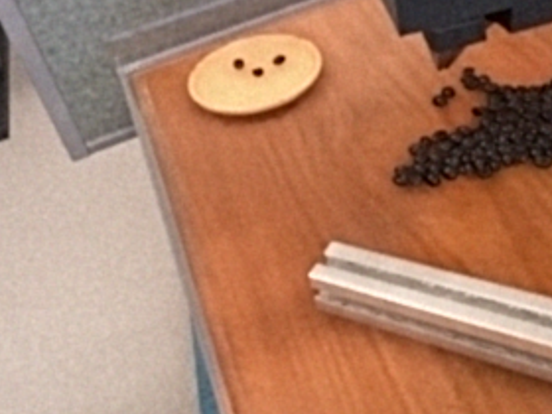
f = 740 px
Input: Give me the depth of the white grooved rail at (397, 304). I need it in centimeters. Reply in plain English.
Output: From the viewpoint of this photo, the white grooved rail at (397, 304) is 27.8 cm away.
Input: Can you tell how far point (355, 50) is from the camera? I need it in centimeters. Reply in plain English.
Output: The distance from the camera to point (355, 50) is 45.6 cm.
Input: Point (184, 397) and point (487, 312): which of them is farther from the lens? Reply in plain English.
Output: Checking point (184, 397) against point (487, 312), the farther from the camera turns out to be point (184, 397).
